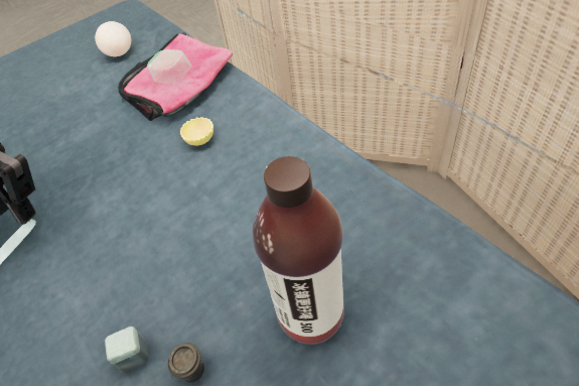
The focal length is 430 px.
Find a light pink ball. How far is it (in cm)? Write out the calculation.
Position in the image: (112, 43)
Endpoints: (95, 38), (130, 38)
Apparent size = 130 - 95 = 35 px
Actual size ≈ 6.1 cm
Distance from the camera = focal length × actual size / apparent size = 430 × 6.1 / 35 = 74.9 cm
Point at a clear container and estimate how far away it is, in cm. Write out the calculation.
Position in the image: (169, 66)
Endpoints: (151, 75), (187, 57)
Apparent size = √((187 - 151)² + (75 - 57)²) = 40 px
Actual size ≈ 6.2 cm
Distance from the camera = focal length × actual size / apparent size = 430 × 6.2 / 40 = 66.7 cm
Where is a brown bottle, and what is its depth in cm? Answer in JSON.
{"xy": [302, 233], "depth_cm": 27.7}
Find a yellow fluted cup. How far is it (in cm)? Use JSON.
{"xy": [193, 134], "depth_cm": 61.2}
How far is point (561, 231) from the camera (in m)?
1.023
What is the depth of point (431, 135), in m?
1.322
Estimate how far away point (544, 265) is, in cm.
112.3
